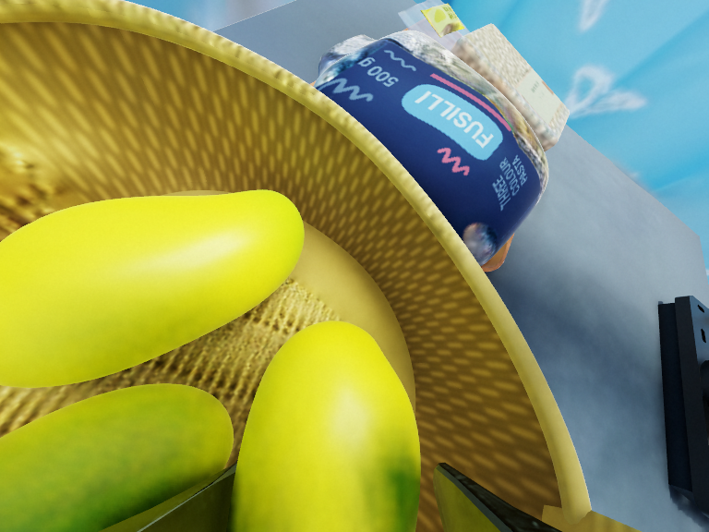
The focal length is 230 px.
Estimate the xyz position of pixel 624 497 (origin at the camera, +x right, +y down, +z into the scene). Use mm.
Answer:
(197, 169, 168)

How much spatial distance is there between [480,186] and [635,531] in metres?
0.146

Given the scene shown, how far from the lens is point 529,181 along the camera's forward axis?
0.160 metres

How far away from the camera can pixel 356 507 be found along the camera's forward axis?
0.062 m

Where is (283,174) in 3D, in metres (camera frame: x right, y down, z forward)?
(-0.040, -0.052, 0.130)

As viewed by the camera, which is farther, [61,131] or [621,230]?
[621,230]

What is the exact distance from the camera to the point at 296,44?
21.2 centimetres

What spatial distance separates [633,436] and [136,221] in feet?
1.172

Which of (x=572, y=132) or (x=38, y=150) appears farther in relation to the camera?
(x=572, y=132)

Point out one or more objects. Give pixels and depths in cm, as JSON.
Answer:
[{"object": "yellow mango", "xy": [90, 326], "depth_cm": 6.5}, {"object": "packet", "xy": [442, 19], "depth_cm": 24.2}]

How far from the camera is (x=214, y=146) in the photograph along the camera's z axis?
0.120 m

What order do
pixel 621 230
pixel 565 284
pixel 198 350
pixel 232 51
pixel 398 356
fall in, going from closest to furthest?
1. pixel 232 51
2. pixel 198 350
3. pixel 398 356
4. pixel 565 284
5. pixel 621 230

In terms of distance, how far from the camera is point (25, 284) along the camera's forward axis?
0.061 metres

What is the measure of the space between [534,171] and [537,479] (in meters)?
0.176

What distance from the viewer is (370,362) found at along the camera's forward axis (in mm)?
84

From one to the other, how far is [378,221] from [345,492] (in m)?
0.104

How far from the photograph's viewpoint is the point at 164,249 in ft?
0.243

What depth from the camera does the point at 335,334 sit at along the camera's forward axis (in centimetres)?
9.0
